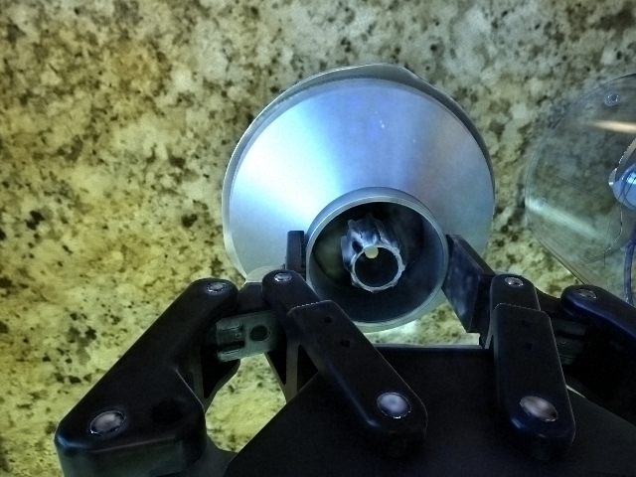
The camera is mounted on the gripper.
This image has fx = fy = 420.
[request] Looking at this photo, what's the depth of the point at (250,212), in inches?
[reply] 7.3 in
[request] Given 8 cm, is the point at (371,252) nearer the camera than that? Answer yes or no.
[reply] No
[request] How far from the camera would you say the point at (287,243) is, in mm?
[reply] 150 mm
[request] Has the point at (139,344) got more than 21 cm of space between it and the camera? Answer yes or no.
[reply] No
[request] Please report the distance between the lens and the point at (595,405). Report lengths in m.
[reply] 0.083 m
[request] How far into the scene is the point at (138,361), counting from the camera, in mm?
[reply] 86 mm
